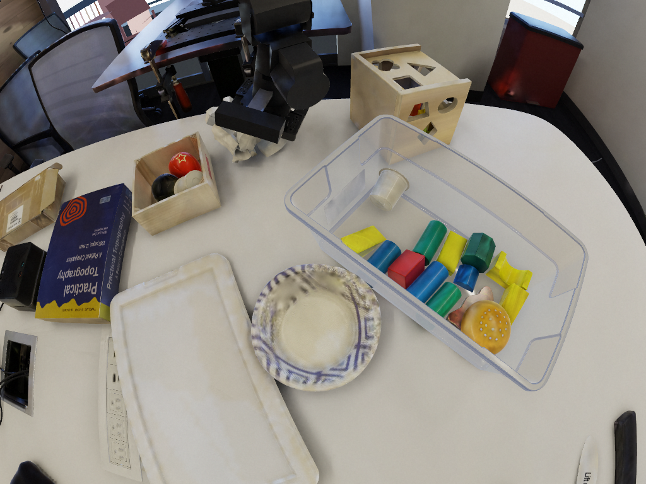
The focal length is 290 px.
The wooden shape sorter cube at [373, 87] — depth? Answer in a sentence.
Answer:
The picture puts the wooden shape sorter cube at [373, 87] at a depth of 15.4 inches.
What's the range from the camera to the point at [452, 403]? Answer in a sentence.
Answer:
From the lens, the point at [452, 403] is about 11.5 inches away.
How far off is the red bin at [526, 40] from the patterned paper bowl at [301, 343]? Answer in a sentence.
Answer:
The distance of the patterned paper bowl at [301, 343] from the red bin at [526, 40] is about 87.7 inches.
Give me the direct distance from the blue block at [463, 274] to the wooden shape sorter cube at [373, 87]. Answer in a sentence.
Answer:
The straight-line distance between the blue block at [463, 274] and the wooden shape sorter cube at [373, 87] is 11.8 inches.
Say which is nearer to the lens: the patterned paper bowl at [301, 343] or the red bin at [526, 40]. Answer in a sentence.
Answer:
Of the patterned paper bowl at [301, 343] and the red bin at [526, 40], the shallower in depth is the patterned paper bowl.
Say which is more distant from the camera: the point at [375, 41] or the blue block at [463, 274]. Answer in a sentence.
Answer:
In this photo, of the point at [375, 41] and the blue block at [463, 274], the more distant one is the point at [375, 41].
10 inches — is the small wooden box at [156, 217] closer than that to the camera?
Answer:
No.
